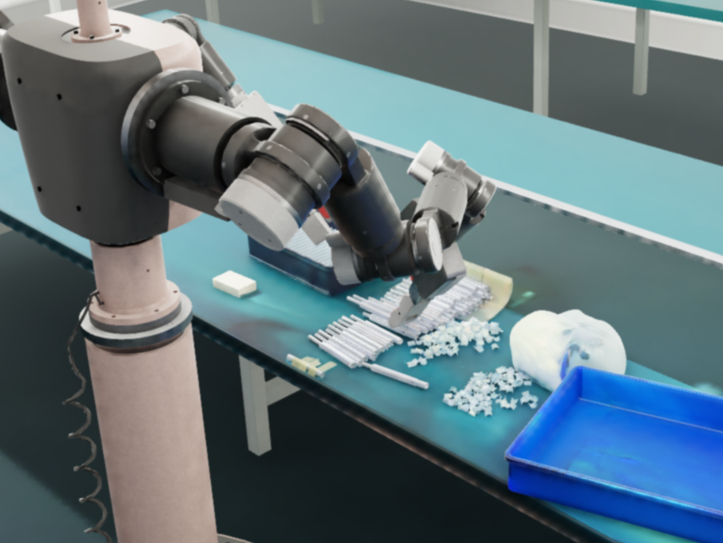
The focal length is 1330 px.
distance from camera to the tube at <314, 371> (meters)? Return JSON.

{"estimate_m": 2.22}

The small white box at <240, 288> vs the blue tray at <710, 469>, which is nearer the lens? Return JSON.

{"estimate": "blue tray"}

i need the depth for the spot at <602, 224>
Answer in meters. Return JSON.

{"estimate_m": 2.70}

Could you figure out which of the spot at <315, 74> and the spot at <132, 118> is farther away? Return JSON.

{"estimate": "spot at <315, 74>"}

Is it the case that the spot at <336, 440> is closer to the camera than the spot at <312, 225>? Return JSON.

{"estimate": false}

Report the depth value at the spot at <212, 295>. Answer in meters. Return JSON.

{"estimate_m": 2.50}

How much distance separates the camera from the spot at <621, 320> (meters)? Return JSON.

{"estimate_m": 2.35}

